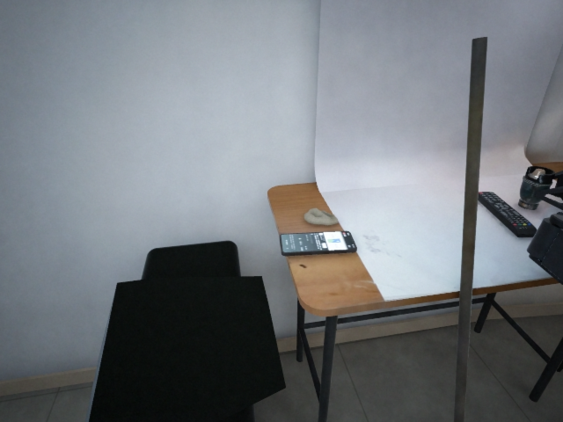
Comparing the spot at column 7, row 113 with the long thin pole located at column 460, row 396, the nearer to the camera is the long thin pole located at column 460, row 396.
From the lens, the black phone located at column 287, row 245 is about 753 millimeters away.
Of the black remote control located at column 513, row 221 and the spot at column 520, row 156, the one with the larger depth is the spot at column 520, row 156.
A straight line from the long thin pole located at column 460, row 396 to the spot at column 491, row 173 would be 683 millimeters long.
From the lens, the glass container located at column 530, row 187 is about 864 millimeters away.
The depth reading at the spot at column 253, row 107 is 915 millimeters.
